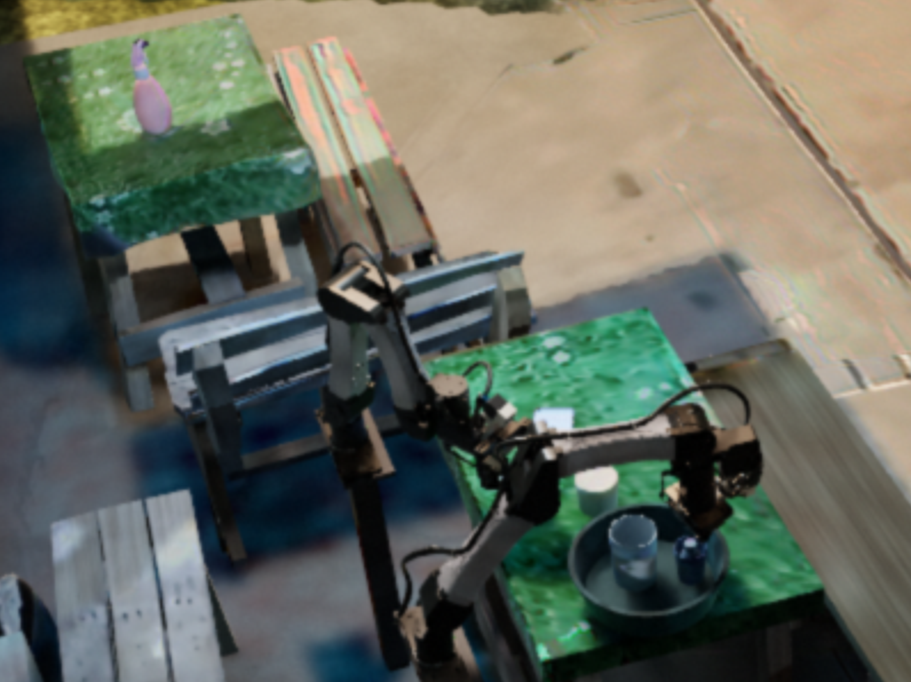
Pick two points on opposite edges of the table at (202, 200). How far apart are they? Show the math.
Physical size: about 55.1 cm
Edges: (73, 236), (320, 169)
Apparent size = sqrt((320 - 73)^2 + (236 - 169)^2) = 256 px
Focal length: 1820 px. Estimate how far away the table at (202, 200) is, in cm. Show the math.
Distance from the camera = focal length * physical size / apparent size = 1820 * 55.1 / 256 = 391.7 cm
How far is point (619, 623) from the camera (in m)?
2.929
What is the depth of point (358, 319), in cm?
298.5
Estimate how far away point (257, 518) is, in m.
4.074
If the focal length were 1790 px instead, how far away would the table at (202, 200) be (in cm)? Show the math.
Distance from the camera = focal length * physical size / apparent size = 1790 * 55.1 / 256 = 385.3 cm
